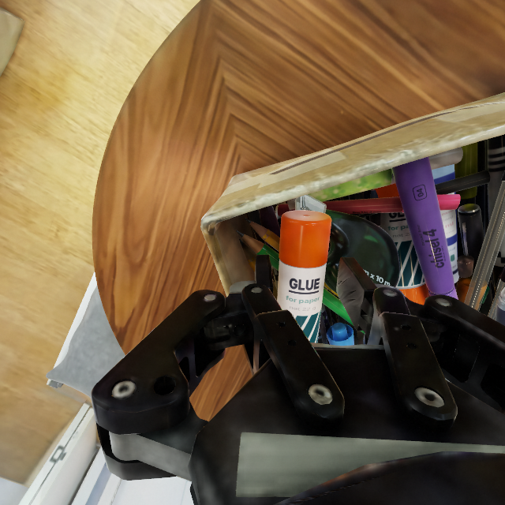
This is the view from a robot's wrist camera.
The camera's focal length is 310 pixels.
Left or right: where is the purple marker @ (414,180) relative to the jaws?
right
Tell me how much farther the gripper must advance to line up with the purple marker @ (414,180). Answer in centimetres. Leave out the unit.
1.0
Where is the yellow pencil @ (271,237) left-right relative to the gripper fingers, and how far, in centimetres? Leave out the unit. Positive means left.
+1.6
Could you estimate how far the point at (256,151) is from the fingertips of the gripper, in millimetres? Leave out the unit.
109
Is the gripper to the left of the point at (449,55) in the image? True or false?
true
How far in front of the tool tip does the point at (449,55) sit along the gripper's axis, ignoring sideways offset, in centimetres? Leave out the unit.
8.0
